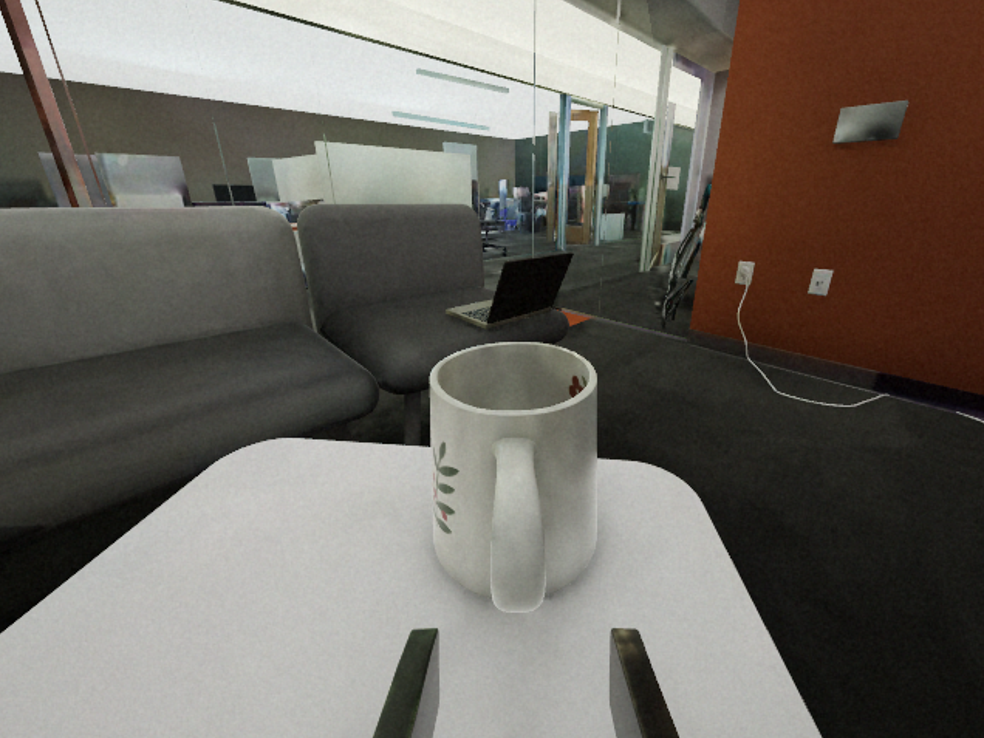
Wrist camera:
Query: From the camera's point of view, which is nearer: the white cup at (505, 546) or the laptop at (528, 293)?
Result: The white cup.
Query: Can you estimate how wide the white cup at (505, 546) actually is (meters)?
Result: About 0.085 m.
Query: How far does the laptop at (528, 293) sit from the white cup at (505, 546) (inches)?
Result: About 41.3 in.
